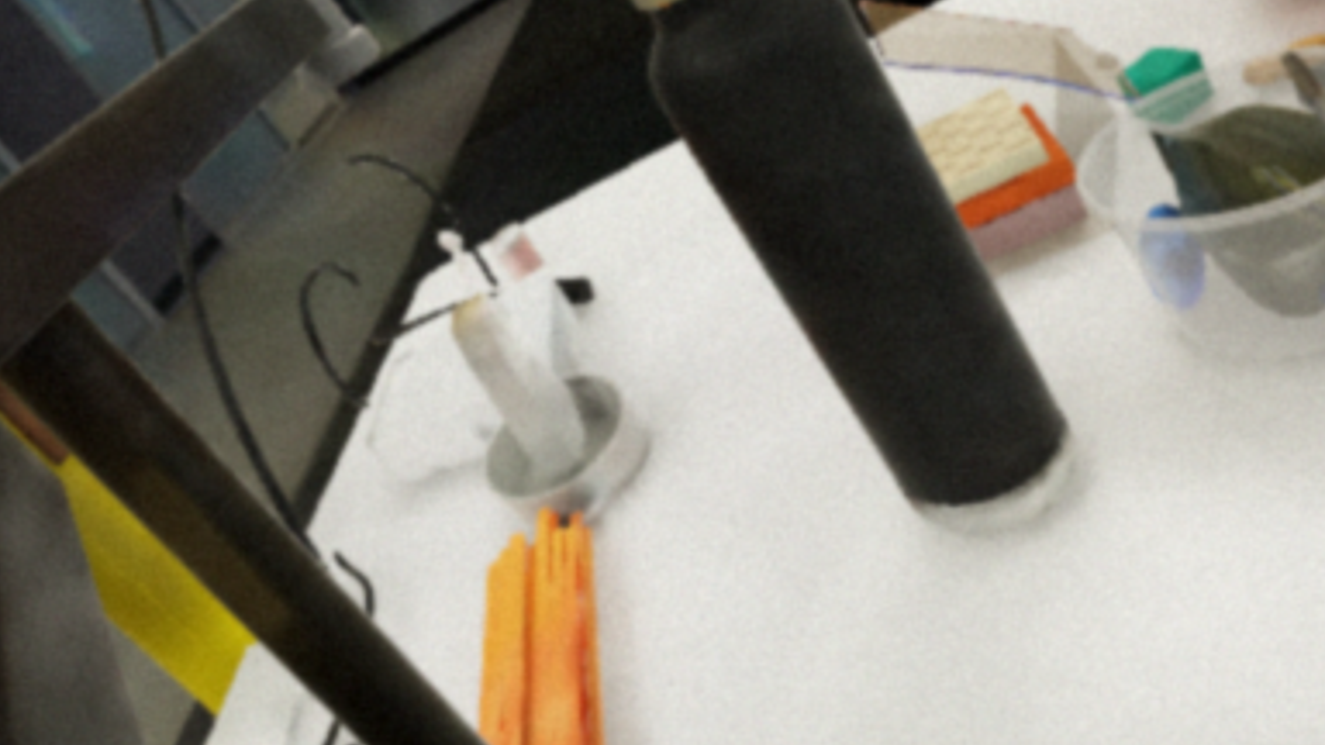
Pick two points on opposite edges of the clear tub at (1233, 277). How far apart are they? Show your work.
True size ≈ 12.8 cm
Opposite edges: (1249, 55), (1249, 355)
Size in the image = 355 - 55 = 300 px
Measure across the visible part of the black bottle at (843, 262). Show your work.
True size ≈ 6.9 cm
Opposite edges: (783, 299), (951, 198)
Size in the image = √((951 - 783)² + (299 - 198)²) = 196 px
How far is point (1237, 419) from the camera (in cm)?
39.5
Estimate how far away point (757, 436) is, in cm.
55.3
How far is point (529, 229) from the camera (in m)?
1.02
